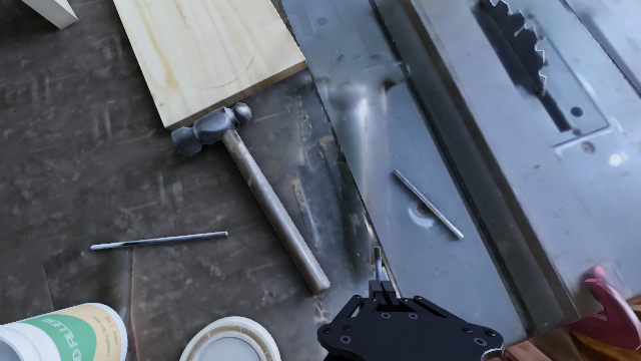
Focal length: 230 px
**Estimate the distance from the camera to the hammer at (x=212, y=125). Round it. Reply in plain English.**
It's about 28 cm away.

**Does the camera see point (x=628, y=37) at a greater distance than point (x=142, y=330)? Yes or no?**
yes

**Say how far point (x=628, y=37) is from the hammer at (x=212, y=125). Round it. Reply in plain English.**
About 57 cm.

